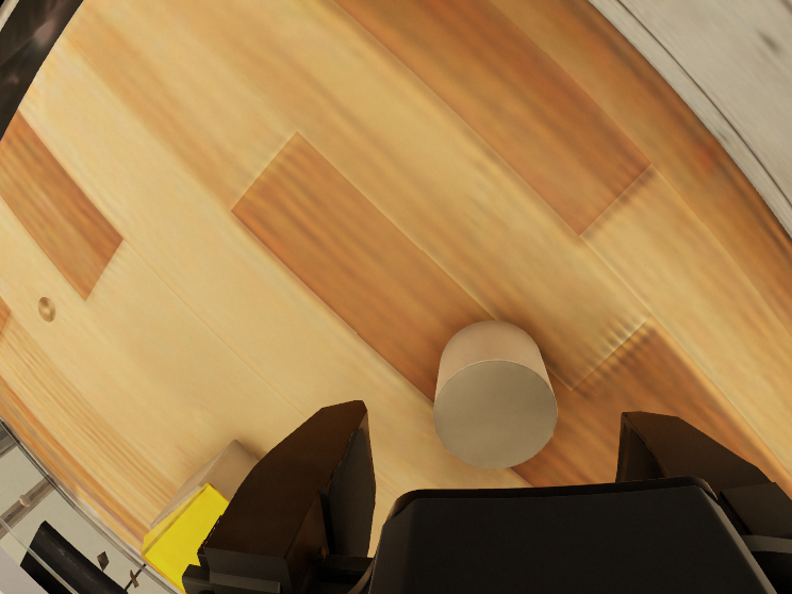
Is the gripper pointing at the beige cylinder @ [505, 397] tightly enough, meaning within 2.4 centimetres?
Yes.
How much more forward travel do the fingers need to be level with point [431, 168]? Use centimetres. Say it as you would aloud.
Four centimetres.
Quick one: gripper-relative move to point [604, 262], all three components? Use centimetres. Say it as you would aloud.
Three centimetres right, three centimetres up, four centimetres forward.
